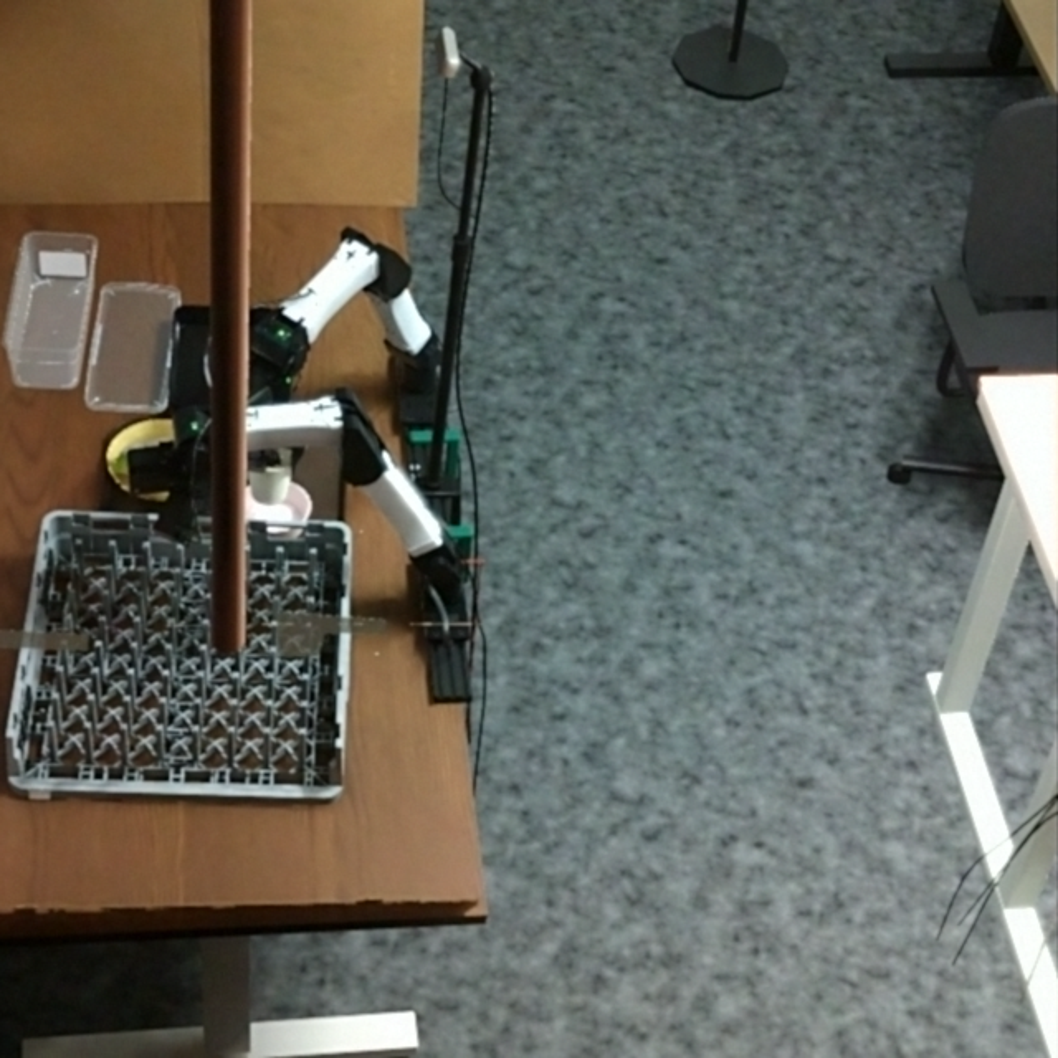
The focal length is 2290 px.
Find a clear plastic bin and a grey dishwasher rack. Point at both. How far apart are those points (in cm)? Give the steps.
Clear plastic bin: at (53, 352), depth: about 392.7 cm
Grey dishwasher rack: at (57, 539), depth: about 369.0 cm
Gap across the image: about 32.4 cm
Depth gap = 392.7 - 369.0 = 23.7 cm
Total distance = sqrt(gap across the image^2 + depth gap^2) = sqrt(32.4^2 + 23.7^2) = 40.1 cm
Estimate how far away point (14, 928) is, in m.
3.239
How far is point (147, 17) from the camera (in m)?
4.098
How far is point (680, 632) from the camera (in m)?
4.752
